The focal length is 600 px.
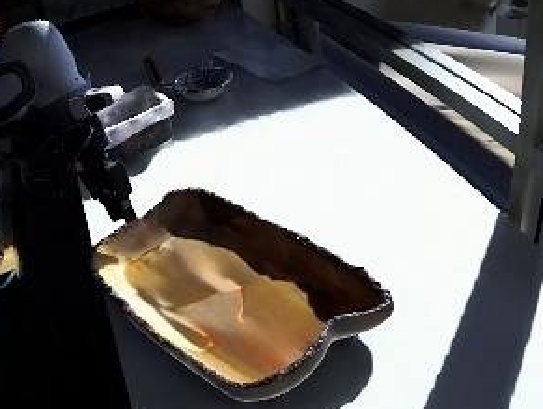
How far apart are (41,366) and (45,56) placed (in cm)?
101.6

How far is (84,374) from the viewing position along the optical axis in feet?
5.629

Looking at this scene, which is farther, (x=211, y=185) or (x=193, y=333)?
(x=211, y=185)

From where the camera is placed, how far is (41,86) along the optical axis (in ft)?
2.759

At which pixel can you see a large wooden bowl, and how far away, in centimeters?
(180, 0), 179.3 centimeters

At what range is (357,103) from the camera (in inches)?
51.67

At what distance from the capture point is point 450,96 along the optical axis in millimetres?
1217

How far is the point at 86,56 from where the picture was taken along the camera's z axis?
72.13 inches

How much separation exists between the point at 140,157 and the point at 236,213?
373 millimetres

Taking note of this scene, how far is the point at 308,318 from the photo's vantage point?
0.790 metres

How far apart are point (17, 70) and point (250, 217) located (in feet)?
1.374

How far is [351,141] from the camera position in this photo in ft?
3.883

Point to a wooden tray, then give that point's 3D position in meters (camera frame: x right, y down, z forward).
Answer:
(191, 245), at (-0.127, 0.065, 0.945)

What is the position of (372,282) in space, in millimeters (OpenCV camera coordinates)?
(131, 99, 766)

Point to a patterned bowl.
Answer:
(193, 79)

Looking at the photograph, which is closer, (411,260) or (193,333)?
(193,333)

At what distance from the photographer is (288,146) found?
3.913 ft

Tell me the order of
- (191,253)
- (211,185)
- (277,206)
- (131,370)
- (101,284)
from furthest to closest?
1. (211,185)
2. (277,206)
3. (191,253)
4. (101,284)
5. (131,370)

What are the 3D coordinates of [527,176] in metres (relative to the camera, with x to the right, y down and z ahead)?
(0.472, -0.062, 1.048)

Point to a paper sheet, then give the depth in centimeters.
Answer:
(262, 64), 154.7 centimeters

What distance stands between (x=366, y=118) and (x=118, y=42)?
39.99 inches
